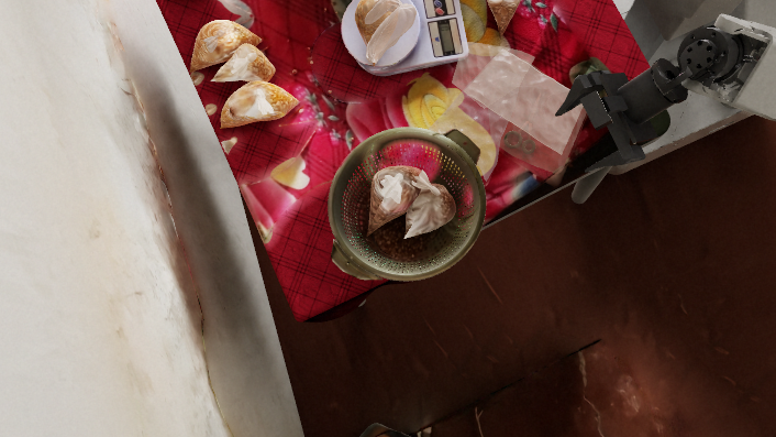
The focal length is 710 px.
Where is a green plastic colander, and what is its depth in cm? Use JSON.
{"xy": [421, 249], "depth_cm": 124.7}
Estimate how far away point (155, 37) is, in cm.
163.9
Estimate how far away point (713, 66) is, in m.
0.843
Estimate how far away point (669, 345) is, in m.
1.904
